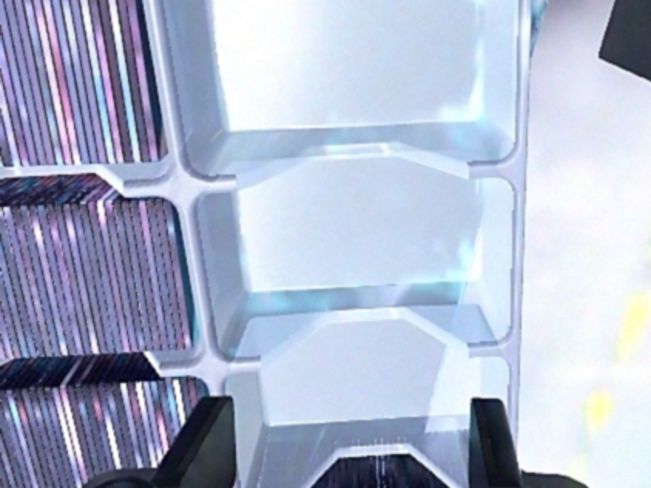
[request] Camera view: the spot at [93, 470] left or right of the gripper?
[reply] Left for the spot at [93, 470].
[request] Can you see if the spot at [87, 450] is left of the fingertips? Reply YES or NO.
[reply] YES.
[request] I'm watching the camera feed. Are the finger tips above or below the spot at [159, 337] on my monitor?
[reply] The finger tips appear below the spot at [159, 337] in the photo.
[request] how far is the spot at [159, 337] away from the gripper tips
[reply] About 0.083 m from the spot at [159, 337].
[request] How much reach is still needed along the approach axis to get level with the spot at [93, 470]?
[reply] Close to 0.058 m.
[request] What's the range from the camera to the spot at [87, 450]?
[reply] Roughly 0.231 m.
